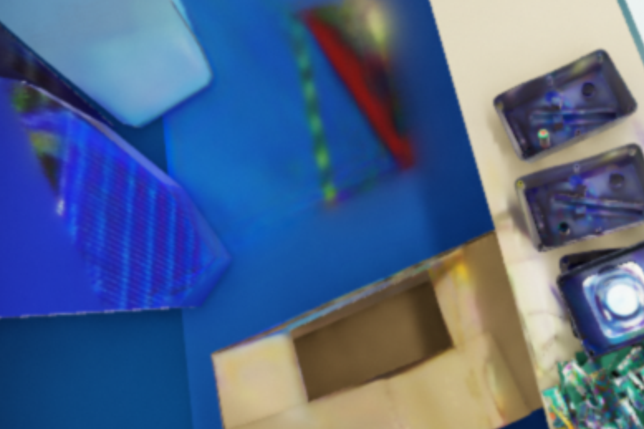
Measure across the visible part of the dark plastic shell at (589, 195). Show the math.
Real span ≈ 14.0 cm
Endpoints: (579, 160), (601, 235)
Span in pixels = sqrt((601 - 579)^2 + (235 - 160)^2) = 78 px
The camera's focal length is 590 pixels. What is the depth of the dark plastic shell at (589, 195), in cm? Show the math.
Distance = focal length * real span / span in pixels = 590 * 14.0 / 78 = 105.9 cm
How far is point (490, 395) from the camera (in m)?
1.389
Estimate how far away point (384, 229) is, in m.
2.000
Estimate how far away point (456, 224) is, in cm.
193.4
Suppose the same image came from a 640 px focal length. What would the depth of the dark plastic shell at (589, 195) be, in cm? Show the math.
Distance = focal length * real span / span in pixels = 640 * 14.0 / 78 = 114.9 cm
